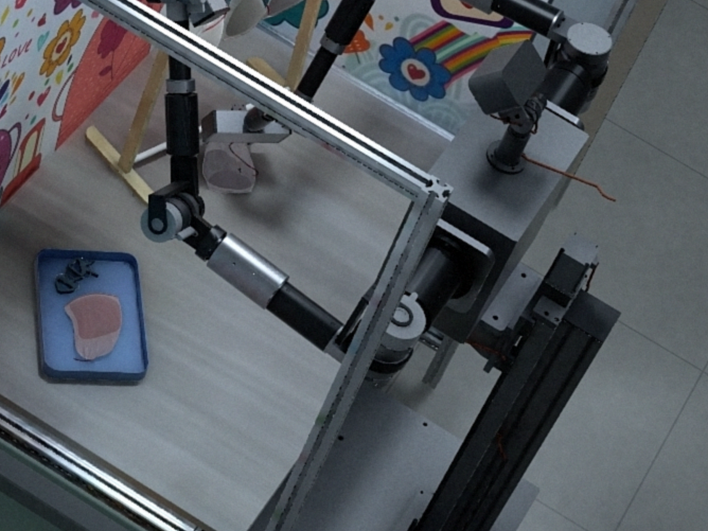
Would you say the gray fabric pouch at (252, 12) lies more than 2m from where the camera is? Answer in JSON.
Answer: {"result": true}
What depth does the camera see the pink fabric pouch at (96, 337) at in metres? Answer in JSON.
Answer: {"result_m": 3.85}
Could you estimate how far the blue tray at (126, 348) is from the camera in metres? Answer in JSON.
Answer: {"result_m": 3.87}
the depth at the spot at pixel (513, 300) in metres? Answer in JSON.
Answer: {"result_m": 3.72}
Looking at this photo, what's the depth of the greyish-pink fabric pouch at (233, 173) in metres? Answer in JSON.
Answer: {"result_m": 4.18}
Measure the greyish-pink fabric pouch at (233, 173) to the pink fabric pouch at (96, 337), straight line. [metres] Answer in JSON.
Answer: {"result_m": 0.50}
